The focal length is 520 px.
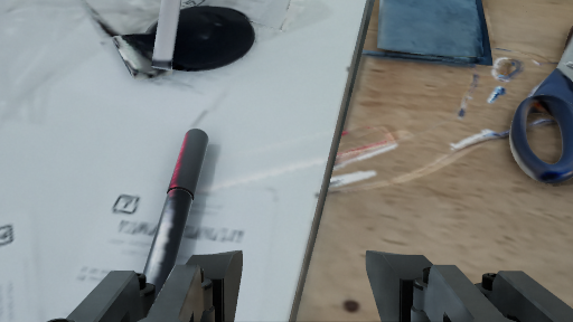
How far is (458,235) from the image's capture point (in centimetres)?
28.9

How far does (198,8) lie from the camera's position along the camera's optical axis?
0.439 m

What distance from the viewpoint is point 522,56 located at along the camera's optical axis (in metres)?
0.407

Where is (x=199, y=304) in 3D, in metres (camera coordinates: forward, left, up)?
(0.113, 0.019, -0.031)

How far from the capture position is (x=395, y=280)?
0.135 meters

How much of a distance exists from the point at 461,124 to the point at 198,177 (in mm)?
179

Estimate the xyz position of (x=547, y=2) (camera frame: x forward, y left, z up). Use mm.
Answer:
(464, -232, 141)

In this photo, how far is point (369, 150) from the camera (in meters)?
0.335

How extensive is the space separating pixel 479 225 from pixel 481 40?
0.583 ft

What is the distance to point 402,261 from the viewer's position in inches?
5.82

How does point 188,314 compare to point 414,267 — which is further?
point 414,267

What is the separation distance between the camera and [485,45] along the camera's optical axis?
41.1 centimetres

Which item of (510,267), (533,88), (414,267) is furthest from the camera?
(533,88)

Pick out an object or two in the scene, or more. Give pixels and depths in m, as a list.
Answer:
- phone stand (205, 30): 0.415 m

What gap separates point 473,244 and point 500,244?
0.048ft

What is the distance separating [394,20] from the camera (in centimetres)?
42.0

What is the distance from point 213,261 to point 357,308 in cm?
13.2
